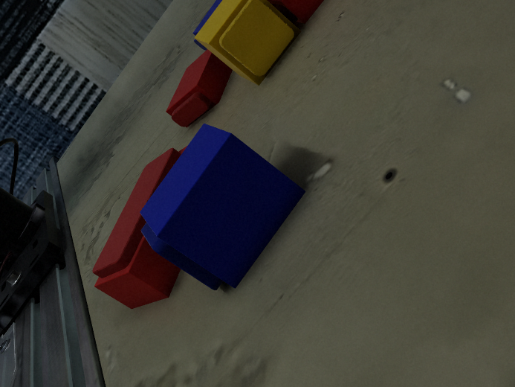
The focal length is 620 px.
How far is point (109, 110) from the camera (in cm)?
63.8
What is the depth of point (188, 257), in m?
0.19
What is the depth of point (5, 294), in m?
0.45
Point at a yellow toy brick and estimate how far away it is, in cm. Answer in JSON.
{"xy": [241, 30], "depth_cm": 28.1}
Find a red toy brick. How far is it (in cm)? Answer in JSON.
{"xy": [195, 94], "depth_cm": 33.1}
